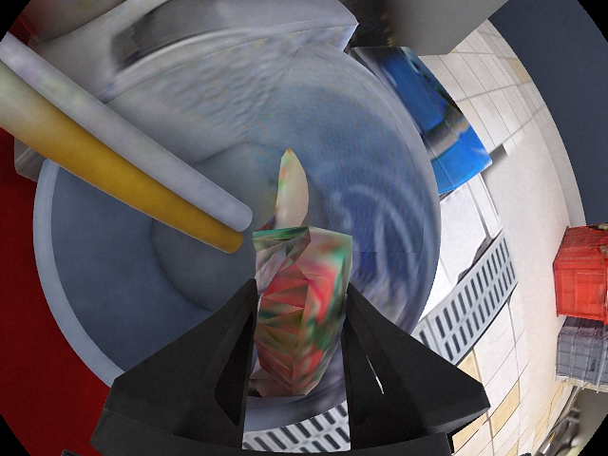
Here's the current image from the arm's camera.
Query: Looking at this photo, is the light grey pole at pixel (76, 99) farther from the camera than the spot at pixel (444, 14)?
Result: no
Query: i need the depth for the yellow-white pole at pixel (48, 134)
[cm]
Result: ~7.0 cm
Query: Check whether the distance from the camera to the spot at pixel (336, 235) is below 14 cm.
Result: yes
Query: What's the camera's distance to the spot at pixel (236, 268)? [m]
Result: ~0.284 m
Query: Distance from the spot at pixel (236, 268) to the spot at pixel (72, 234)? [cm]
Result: ~18.8 cm
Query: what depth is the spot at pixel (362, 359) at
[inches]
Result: ~3.4 in
